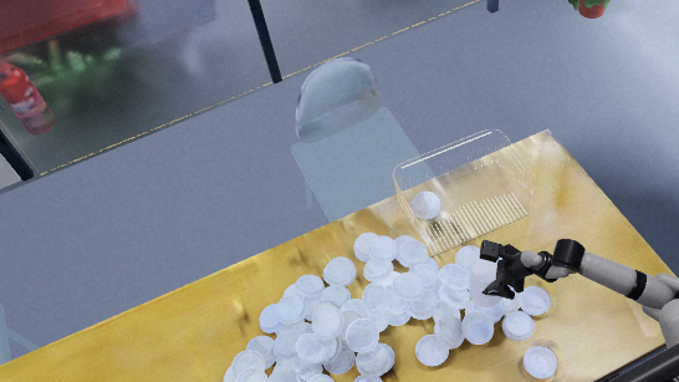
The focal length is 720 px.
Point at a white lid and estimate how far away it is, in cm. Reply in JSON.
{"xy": [382, 273], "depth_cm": 195.8}
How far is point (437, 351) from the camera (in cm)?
183.9
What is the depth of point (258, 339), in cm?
188.0
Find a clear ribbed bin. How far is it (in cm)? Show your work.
Location: (471, 217)
Edges: (405, 215), (525, 163)
Apparent span = sqrt((525 - 405)^2 + (215 - 163)^2) = 131 px
Actual span: about 37.1 cm
Depth = focal length * actual span / apparent span = 720 * 37.1 / 131 = 203.9 cm
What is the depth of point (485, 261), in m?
1.749
